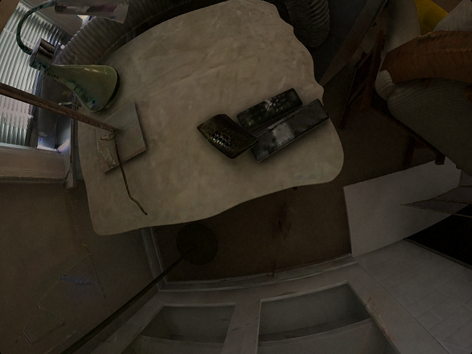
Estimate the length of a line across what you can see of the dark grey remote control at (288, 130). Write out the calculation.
True size ≈ 4.8 cm
Opposite edges: (281, 119), (294, 140)
Size in pixels = √((294 - 281)² + (140 - 119)²) = 25 px
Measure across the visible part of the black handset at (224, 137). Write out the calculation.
True size ≈ 6.3 cm
Opposite edges: (216, 148), (236, 122)
Size in pixels = √((236 - 216)² + (148 - 122)²) = 33 px
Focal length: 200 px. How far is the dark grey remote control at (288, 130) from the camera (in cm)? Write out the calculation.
Depth = focal length · true size / size in pixels = 200 · 4.8 / 25 = 38.4 cm
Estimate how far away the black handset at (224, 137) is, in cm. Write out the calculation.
Depth = focal length · true size / size in pixels = 200 · 6.3 / 33 = 38.2 cm
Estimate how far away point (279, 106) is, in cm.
38.8
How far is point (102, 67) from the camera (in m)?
0.403
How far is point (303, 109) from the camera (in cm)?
37.4
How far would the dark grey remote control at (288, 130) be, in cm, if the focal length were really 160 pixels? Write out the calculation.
Depth = focal length · true size / size in pixels = 160 · 4.8 / 25 = 30.7 cm
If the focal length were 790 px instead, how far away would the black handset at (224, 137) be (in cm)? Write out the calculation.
Depth = focal length · true size / size in pixels = 790 · 6.3 / 33 = 150.8 cm
